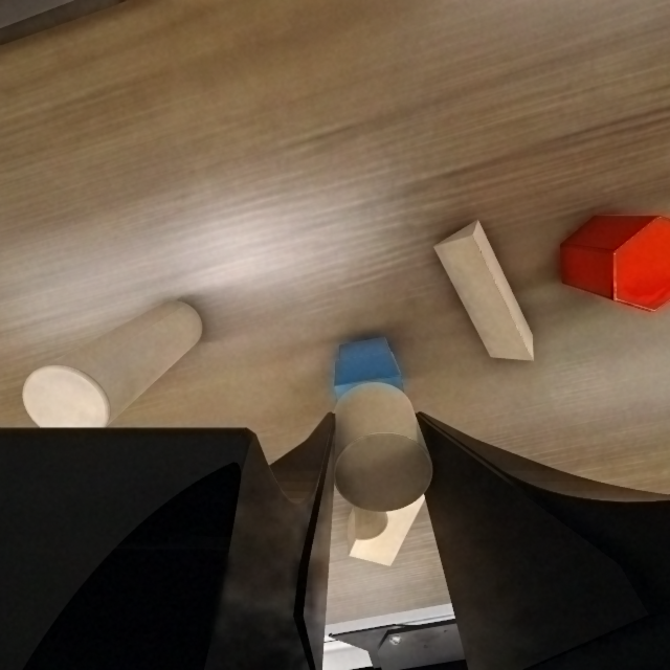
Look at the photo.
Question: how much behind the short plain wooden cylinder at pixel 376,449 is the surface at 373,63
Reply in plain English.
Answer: 6.4 cm more distance.

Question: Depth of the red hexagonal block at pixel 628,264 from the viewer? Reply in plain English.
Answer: That's 15.6 cm.

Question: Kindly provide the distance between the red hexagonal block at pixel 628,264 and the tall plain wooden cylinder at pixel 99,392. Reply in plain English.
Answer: Approximately 21.6 cm.

